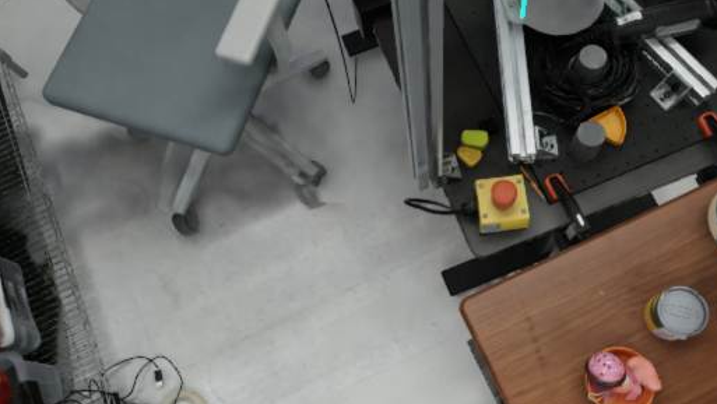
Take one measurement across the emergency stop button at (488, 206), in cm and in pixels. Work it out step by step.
Physical span: about 10.0 cm
Endpoints: (461, 210), (526, 201)
Span in the image = sqrt((526 - 461)^2 + (210 - 201)^2) = 66 px
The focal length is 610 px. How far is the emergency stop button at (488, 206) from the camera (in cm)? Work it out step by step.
Depth = focal length * physical span / span in the image = 610 * 10.0 / 66 = 92.4 cm
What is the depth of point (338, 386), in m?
1.58
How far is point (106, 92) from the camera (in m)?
1.33
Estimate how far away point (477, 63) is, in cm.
102.9
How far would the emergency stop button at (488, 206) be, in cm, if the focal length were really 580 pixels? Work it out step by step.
Depth = focal length * physical span / span in the image = 580 * 10.0 / 66 = 87.9 cm
